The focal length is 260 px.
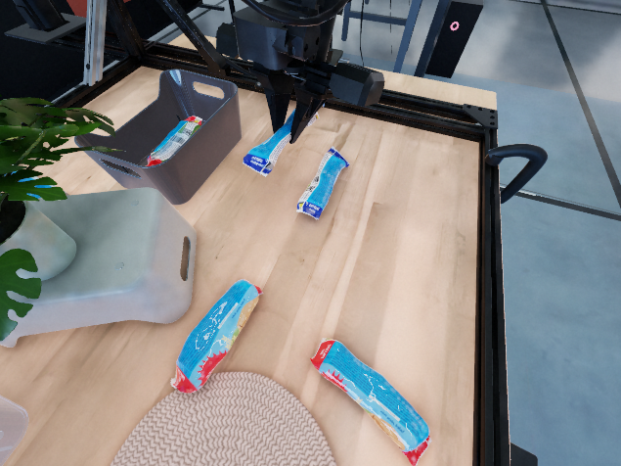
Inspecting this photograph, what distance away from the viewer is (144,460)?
22.2cm

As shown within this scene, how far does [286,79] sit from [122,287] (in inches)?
10.84

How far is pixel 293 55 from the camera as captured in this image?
0.217 metres

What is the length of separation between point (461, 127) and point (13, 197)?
21.68 inches

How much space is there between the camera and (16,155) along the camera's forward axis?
177 millimetres

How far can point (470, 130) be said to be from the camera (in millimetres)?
450

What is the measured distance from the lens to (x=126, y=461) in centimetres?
22.2

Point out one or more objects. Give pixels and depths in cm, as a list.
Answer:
- green potted plant (37,256): 20.2 cm
- blue granola bar (332,353): 25.7 cm

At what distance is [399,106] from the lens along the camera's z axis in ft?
1.678

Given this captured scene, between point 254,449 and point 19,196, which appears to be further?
point 254,449

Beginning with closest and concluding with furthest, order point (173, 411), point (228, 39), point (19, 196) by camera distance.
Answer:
point (19, 196), point (173, 411), point (228, 39)

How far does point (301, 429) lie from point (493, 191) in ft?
1.275

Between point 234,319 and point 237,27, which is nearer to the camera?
point 237,27

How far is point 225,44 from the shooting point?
0.930ft

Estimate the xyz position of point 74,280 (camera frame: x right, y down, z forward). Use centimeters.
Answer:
(-20.1, 4.0, 22.4)

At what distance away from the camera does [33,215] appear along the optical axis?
0.195 meters

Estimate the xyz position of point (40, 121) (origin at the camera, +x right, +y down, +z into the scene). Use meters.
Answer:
(-0.215, -0.089, 0.208)

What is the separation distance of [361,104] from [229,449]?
0.333 m
